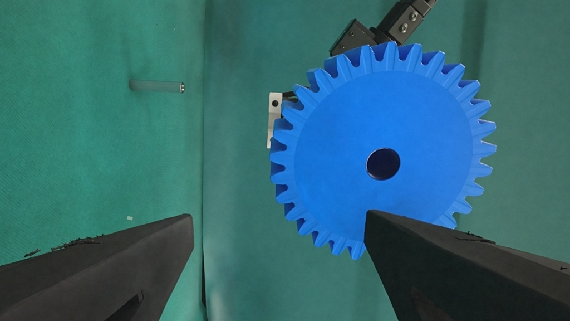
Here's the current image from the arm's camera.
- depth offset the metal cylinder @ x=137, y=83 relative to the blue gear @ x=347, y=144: 0.173m.
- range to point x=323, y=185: 0.123m.
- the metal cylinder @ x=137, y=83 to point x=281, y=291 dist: 0.539m.
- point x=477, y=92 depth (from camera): 0.609m.
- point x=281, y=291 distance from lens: 0.646m.
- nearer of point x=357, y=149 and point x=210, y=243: Point x=357, y=149.
